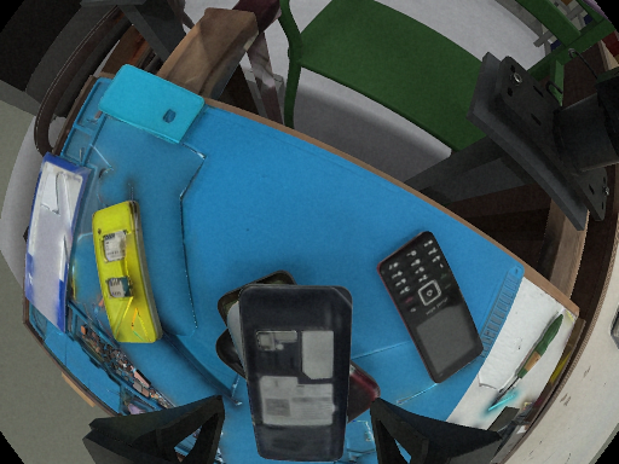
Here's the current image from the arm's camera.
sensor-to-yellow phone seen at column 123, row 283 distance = 17.2 centimetres.
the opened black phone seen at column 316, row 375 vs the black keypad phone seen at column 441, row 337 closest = The opened black phone.
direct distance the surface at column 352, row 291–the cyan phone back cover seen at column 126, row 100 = 26.8 centimetres.
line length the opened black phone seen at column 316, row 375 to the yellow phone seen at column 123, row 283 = 17.1 centimetres.
